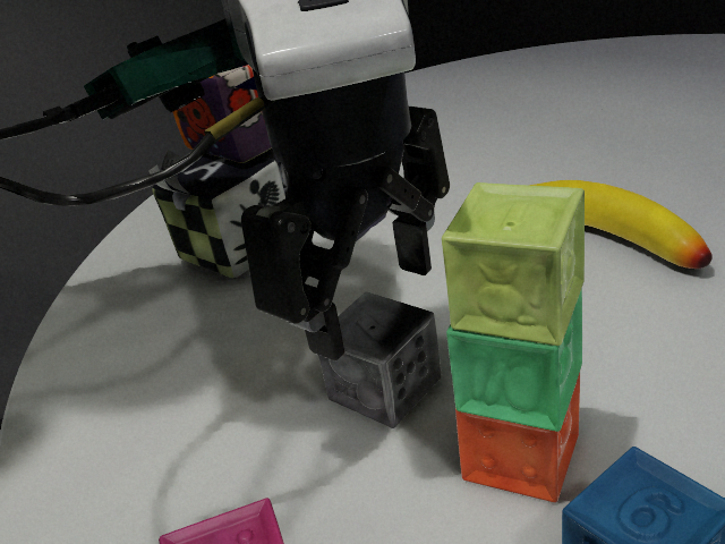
Question: I need to know which of the yellow banana at column 608, row 207 and the point at column 449, row 236 is farther from the camera.
[A] the yellow banana at column 608, row 207 [B] the point at column 449, row 236
Answer: [A] the yellow banana at column 608, row 207

Question: Is the separation between the grey block at column 391, row 358 and the camera under 0.6 m?
[A] No [B] Yes
Answer: [B] Yes

Question: In the actual world, the yellow banana at column 608, row 207 is how far from the orange block at column 491, row 451?
[A] 0.081 m [B] 0.260 m [C] 0.176 m [D] 0.119 m
Answer: [B] 0.260 m

Question: From where the camera is, is the orange block at column 491, row 451 the more distant one compared to the light green block at column 497, row 265?
[A] Yes [B] No
Answer: [A] Yes

Question: Let me know whether the point at column 442, row 121 is farther from the camera than 0.3 m.
[A] Yes [B] No
Answer: [A] Yes

Question: What's the z-distance of the point at column 51, row 535 from the camera?
[A] 0.444 m [B] 0.949 m
Answer: [A] 0.444 m

Question: Would the point at column 644, row 215 be more than 1 m from the camera in this shot?
[A] No [B] Yes
Answer: [A] No

